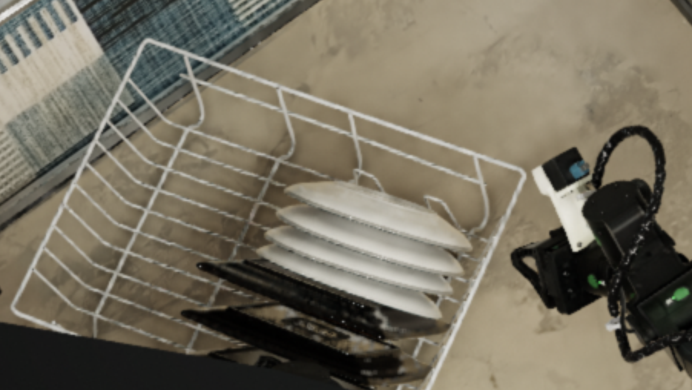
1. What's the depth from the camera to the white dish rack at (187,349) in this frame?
approximately 3.86 m
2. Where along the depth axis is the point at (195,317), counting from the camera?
approximately 3.67 m
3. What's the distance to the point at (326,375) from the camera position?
approximately 3.43 m
